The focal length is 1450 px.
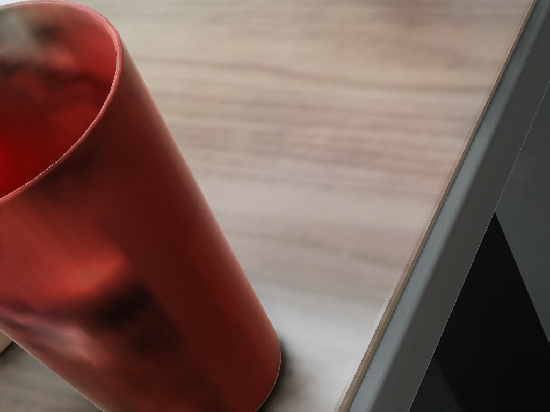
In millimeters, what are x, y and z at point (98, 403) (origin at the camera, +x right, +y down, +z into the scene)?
(-54, 60, 441)

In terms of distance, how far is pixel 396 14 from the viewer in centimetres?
55.4

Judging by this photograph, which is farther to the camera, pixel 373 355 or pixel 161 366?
pixel 373 355

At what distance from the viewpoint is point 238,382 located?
439 mm

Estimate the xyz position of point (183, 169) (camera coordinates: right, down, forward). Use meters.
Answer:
(-0.026, -0.010, 0.413)

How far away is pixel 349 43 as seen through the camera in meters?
0.553

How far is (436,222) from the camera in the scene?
1.572 ft

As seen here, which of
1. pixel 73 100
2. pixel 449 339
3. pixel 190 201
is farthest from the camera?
pixel 449 339

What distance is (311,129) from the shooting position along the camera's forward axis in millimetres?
529

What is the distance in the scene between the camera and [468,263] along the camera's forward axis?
48.8 centimetres

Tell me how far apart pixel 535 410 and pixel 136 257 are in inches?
14.46

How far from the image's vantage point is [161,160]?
0.398 m

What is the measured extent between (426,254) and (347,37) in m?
0.118

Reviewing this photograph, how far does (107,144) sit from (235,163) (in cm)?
15.9

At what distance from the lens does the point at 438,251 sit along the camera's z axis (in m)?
0.471

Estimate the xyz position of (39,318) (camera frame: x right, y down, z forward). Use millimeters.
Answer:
(-65, 31, 400)

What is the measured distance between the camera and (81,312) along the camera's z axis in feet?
1.306

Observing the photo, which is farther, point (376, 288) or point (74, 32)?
point (376, 288)

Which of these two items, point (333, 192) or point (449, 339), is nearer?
point (333, 192)

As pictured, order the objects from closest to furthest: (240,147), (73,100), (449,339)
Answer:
(73,100), (240,147), (449,339)

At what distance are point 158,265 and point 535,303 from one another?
1.053 m

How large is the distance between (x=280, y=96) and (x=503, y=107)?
0.089m

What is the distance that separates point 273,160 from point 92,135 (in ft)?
0.530
